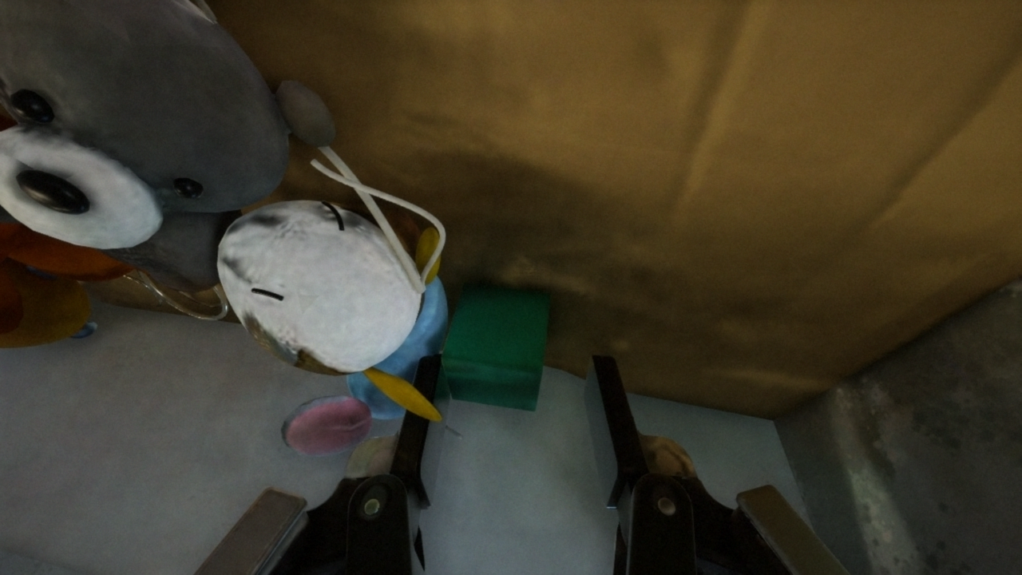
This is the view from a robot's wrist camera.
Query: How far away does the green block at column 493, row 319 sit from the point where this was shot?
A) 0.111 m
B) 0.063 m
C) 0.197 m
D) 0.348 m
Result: A) 0.111 m
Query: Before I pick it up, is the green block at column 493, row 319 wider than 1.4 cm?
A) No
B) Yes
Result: B) Yes
